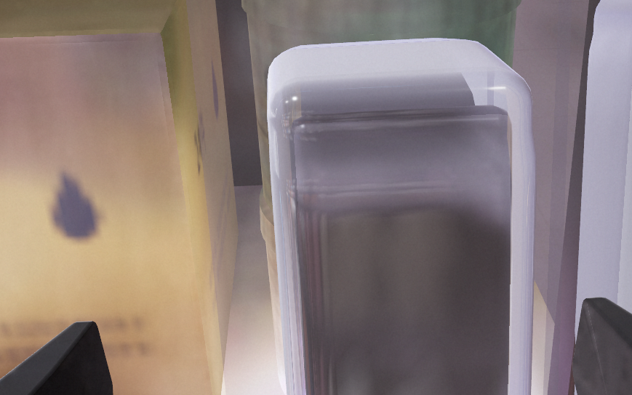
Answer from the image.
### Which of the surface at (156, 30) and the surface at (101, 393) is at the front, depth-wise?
The nearer one is the surface at (101, 393).

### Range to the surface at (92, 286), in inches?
The surface at (92, 286) sits about 15.0 inches away.

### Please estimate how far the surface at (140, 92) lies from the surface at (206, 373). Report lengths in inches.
About 5.7 inches.

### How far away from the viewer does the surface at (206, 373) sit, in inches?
Around 15.9 inches.

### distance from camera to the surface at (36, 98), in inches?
I'd say 13.4 inches.

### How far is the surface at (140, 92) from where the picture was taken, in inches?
Around 13.4 inches.

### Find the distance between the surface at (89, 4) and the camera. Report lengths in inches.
The camera is 14.5 inches from the surface at (89, 4).

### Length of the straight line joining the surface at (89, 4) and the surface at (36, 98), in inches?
2.2 inches or so.

